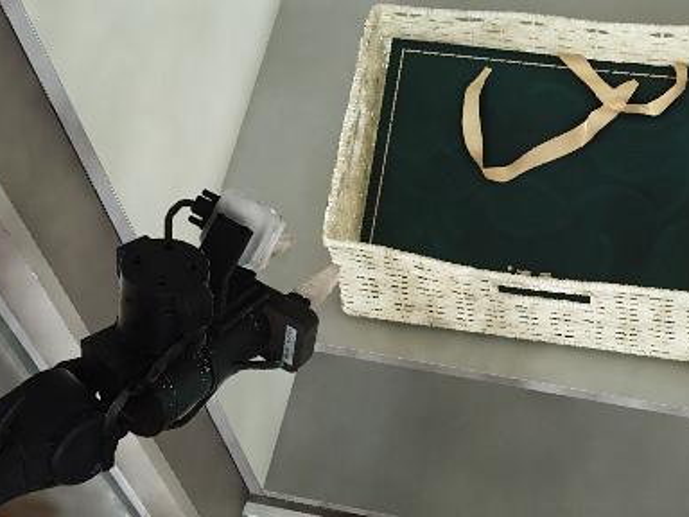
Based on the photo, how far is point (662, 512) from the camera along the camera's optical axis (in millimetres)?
1924

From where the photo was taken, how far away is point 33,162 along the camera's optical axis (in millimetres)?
1290

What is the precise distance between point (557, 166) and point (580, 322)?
150 mm

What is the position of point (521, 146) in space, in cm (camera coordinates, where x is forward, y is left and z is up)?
(157.9, -15.6, 9.9)

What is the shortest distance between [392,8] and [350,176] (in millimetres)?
156

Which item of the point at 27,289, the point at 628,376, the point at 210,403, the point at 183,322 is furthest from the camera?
the point at 210,403

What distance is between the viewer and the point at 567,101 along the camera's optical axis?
157.8 centimetres

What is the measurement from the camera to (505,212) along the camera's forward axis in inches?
61.84

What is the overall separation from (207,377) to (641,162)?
1.726ft

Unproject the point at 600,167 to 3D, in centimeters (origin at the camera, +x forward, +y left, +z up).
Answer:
(156.2, -22.4, 7.9)

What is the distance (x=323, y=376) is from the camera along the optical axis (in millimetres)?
2052

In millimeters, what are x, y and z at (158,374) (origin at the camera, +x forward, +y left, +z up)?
(1141, 118, -74)

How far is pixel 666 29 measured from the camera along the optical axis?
1522 millimetres

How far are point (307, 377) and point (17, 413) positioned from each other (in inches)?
37.06

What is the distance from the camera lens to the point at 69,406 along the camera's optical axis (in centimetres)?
112.7

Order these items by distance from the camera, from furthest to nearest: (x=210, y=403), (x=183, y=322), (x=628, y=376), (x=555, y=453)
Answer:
1. (x=555, y=453)
2. (x=210, y=403)
3. (x=628, y=376)
4. (x=183, y=322)

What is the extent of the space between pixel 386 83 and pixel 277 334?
0.428 meters

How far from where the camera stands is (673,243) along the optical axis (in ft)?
5.045

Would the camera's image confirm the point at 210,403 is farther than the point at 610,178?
Yes

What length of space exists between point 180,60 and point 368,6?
30.0 cm

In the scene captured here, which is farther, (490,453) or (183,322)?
(490,453)

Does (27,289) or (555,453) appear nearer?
(27,289)

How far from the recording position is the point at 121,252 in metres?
1.157
